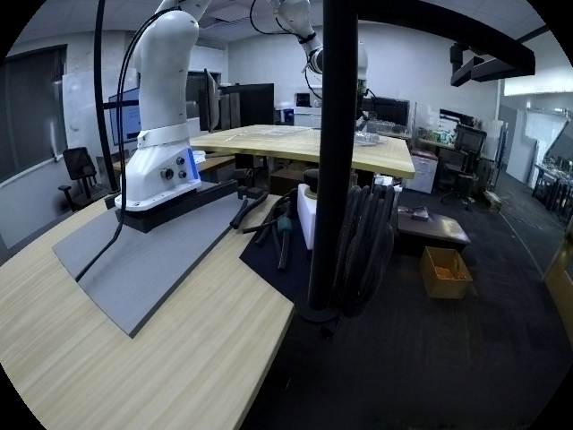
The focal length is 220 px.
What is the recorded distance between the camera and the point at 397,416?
0.582 meters

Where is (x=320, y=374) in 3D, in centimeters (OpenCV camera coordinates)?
(15.2, 72.5, 82.0)

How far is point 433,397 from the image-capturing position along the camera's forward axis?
0.613 m

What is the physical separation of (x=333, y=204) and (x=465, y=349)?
1.359 meters

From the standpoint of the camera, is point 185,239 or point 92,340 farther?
point 185,239

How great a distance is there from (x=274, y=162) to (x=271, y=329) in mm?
1705

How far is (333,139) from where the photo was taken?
0.155m

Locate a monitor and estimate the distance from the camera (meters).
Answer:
[209,101], 0.982 meters

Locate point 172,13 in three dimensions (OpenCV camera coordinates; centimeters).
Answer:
(-20.5, -36.1, 24.3)

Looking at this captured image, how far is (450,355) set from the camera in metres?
0.786

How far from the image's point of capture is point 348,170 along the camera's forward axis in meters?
0.169

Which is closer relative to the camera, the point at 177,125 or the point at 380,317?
the point at 177,125

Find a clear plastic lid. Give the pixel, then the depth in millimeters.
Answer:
[267,130], 1043 millimeters

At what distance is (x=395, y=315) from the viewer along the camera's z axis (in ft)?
3.570

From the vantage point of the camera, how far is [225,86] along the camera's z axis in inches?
57.11

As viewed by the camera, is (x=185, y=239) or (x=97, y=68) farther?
(x=97, y=68)

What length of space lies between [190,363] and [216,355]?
1.21 inches

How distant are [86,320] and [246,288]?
25.0cm

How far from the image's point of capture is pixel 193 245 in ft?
1.153
